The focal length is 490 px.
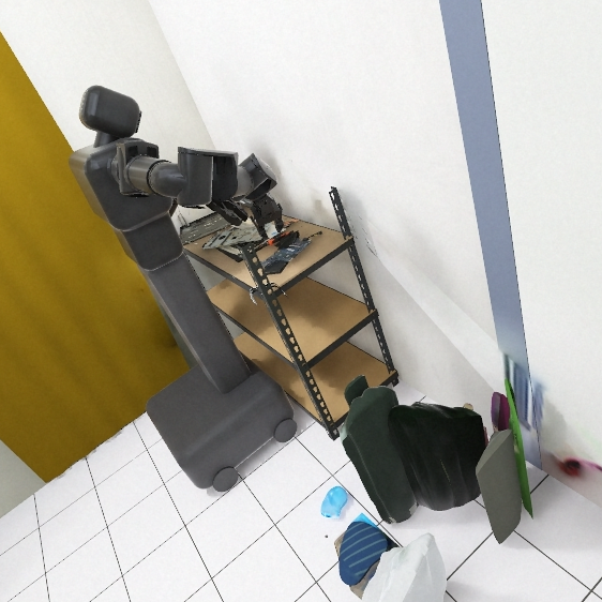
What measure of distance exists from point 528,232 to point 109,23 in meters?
1.700

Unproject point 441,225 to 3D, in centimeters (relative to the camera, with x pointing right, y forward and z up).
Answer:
(34.2, 118.7, 18.3)

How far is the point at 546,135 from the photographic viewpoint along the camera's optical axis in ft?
2.706

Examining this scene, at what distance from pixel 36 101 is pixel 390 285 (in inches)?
55.85

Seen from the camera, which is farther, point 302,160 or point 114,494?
point 114,494

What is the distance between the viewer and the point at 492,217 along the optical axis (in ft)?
3.386

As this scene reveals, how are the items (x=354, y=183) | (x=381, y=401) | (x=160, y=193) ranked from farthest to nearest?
1. (x=354, y=183)
2. (x=381, y=401)
3. (x=160, y=193)

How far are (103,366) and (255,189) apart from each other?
48.35 inches

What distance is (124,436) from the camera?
7.388 feet

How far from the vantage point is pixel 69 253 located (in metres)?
1.949

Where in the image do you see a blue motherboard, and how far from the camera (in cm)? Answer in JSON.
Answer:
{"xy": [287, 254], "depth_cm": 158.1}

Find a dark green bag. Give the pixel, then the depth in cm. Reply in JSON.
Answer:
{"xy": [372, 447], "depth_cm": 126.4}

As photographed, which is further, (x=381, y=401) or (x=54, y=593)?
(x=54, y=593)

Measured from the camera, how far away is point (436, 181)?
3.658 ft

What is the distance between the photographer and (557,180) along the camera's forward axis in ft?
2.808

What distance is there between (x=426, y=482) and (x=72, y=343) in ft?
4.994

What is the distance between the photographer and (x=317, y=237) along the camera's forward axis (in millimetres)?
1637

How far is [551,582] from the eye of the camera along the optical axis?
120.3 cm

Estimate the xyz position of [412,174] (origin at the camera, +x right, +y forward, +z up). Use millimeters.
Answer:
(267, 1168, 303)
